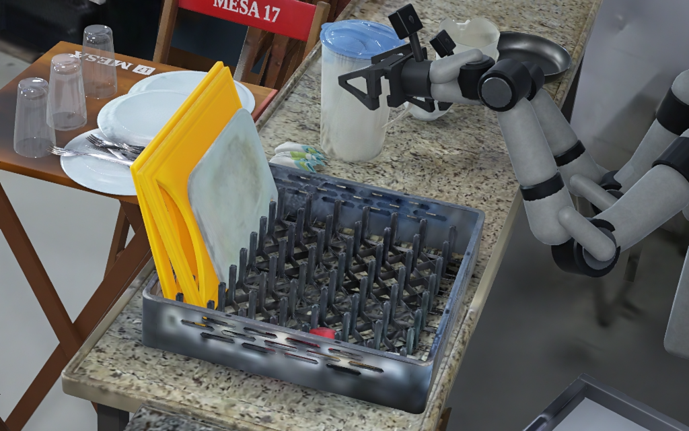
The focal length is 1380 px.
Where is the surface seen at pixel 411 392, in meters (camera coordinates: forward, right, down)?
(2.156, 0.105, 0.277)

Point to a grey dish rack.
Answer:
[395, 388]

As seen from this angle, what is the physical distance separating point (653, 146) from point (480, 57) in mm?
632

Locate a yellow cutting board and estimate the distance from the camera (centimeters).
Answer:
(194,145), 231.9 centimeters

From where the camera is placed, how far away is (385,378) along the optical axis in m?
2.156

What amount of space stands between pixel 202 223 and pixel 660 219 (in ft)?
2.445

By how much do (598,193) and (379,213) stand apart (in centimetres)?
41.3

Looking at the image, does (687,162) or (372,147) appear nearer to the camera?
(687,162)

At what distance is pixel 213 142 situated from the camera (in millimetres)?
2381

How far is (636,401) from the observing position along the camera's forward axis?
7.289 ft

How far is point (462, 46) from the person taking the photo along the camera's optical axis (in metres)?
2.970

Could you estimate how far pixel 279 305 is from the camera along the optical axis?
2.376 metres

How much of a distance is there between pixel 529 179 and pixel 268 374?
0.539 meters

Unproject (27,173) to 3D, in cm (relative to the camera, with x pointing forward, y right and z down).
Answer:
(268.0, -61.5, -8.2)

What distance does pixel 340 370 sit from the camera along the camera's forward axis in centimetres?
218.3

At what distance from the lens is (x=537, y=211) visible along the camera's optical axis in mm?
2026

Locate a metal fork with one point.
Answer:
(67,153)

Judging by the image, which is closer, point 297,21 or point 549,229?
point 549,229

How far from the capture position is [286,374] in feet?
7.242

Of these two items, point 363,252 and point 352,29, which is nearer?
point 363,252
